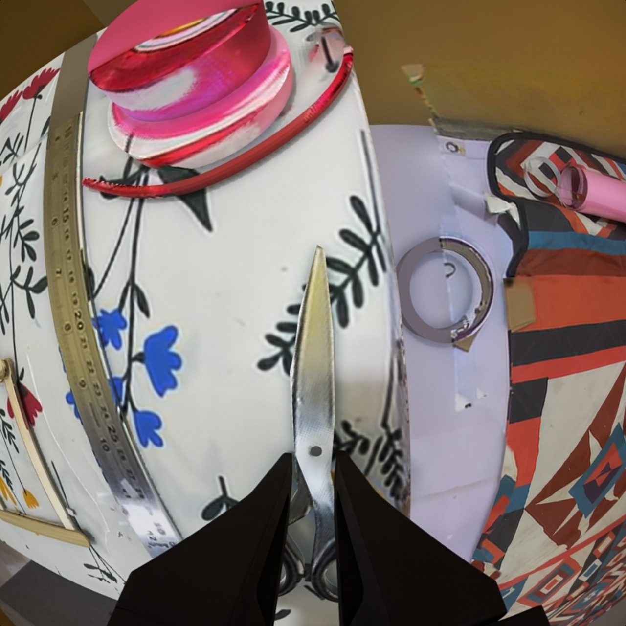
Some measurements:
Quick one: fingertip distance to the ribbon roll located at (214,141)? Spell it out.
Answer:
five inches
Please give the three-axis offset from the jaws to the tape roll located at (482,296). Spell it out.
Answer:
seven inches to the right / one inch up / eight inches forward
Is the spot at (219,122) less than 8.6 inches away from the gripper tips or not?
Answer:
yes
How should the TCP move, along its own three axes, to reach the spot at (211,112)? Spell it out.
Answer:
one inch to the left / five inches up / one inch forward
